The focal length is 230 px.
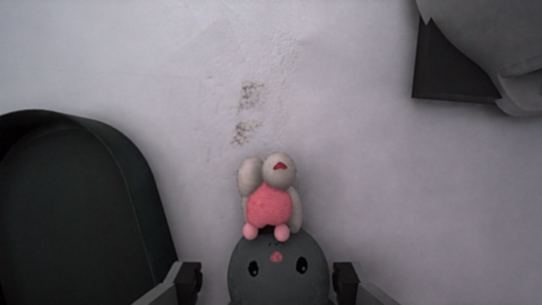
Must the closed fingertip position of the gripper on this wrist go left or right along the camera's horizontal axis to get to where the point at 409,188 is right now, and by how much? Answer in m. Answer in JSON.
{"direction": "right", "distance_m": 0.100}

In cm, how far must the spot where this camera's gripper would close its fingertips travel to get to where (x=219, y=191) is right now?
6.5

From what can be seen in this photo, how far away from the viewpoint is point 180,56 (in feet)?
0.590

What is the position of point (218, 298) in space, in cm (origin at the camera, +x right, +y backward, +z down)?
(-4.0, -17.3, 11.0)

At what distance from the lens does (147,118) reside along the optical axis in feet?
0.595

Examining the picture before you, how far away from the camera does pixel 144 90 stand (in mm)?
182

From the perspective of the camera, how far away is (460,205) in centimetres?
15.8

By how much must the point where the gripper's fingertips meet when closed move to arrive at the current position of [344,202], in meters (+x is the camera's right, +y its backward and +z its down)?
(0.055, -0.027, -0.034)

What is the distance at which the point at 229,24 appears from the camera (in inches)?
6.95

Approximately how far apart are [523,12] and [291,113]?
12.8 centimetres

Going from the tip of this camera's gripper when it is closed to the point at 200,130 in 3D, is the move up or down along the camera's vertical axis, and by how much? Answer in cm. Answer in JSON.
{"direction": "up", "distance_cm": 8.7}

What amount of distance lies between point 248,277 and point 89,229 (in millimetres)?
142

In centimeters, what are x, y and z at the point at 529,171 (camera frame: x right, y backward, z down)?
(17.4, -15.4, 1.3)

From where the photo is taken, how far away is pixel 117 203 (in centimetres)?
17.9

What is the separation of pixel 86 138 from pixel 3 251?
11.7 cm

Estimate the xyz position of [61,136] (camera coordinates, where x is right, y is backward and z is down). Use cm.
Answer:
(-17.0, -18.5, -1.3)

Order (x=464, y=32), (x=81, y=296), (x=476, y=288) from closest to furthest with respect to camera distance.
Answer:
(x=464, y=32)
(x=476, y=288)
(x=81, y=296)

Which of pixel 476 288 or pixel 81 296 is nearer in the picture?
pixel 476 288

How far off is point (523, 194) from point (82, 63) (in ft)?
1.120

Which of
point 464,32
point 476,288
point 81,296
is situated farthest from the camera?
point 81,296

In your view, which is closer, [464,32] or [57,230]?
[464,32]

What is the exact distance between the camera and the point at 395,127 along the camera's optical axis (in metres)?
0.163

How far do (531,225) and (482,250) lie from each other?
3.5 centimetres

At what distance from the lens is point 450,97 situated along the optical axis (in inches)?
5.88

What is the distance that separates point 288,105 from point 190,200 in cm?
10.4

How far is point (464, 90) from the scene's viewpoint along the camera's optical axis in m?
0.143

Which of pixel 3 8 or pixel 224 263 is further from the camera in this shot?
pixel 3 8
